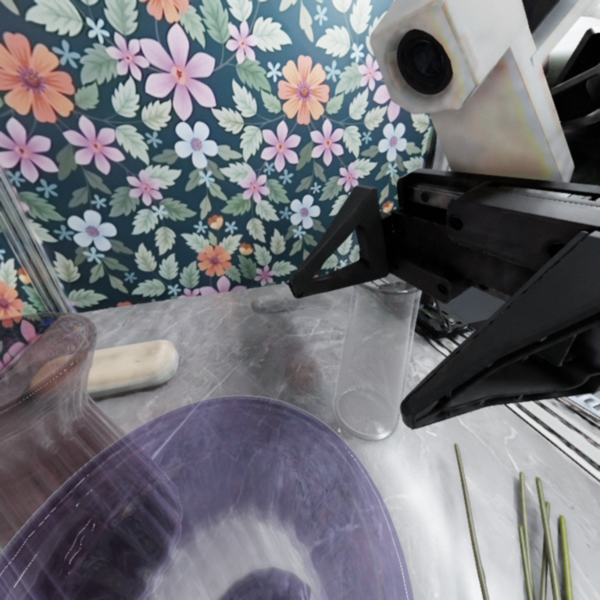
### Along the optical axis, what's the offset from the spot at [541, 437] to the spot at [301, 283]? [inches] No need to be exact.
Roughly -6 inches

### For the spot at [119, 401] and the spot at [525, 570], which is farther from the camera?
The spot at [119, 401]

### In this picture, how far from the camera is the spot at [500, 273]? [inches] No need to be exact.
Roughly 5 inches

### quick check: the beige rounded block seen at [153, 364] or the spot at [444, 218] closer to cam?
The spot at [444, 218]

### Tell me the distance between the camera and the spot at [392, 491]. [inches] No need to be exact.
Roughly 10 inches

